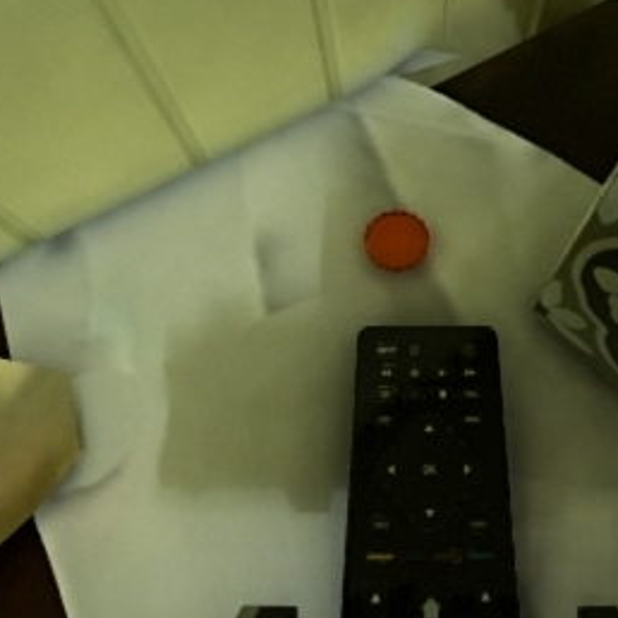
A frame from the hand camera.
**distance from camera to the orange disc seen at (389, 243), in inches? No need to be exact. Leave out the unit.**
9

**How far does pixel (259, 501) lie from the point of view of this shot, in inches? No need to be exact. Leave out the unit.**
8

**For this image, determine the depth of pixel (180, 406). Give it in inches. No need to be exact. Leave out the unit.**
9

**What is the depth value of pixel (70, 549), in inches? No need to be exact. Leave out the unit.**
9

